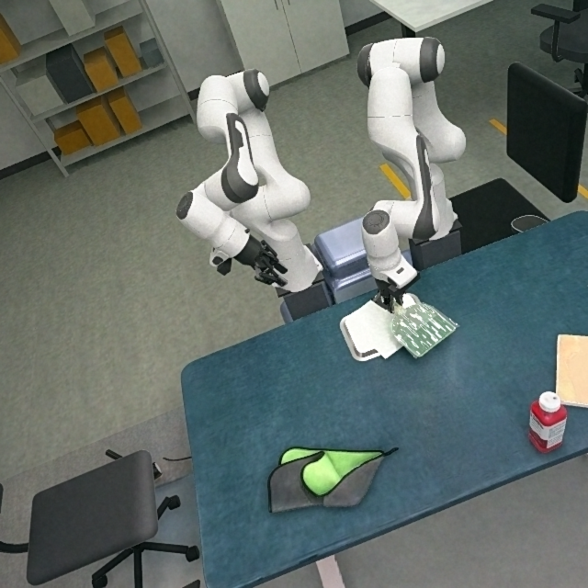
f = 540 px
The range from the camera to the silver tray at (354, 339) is 1.6 meters.
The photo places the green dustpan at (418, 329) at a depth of 1.5 meters.
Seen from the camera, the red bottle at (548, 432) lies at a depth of 1.2 meters.
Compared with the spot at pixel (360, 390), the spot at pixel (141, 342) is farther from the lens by 1.5 meters.
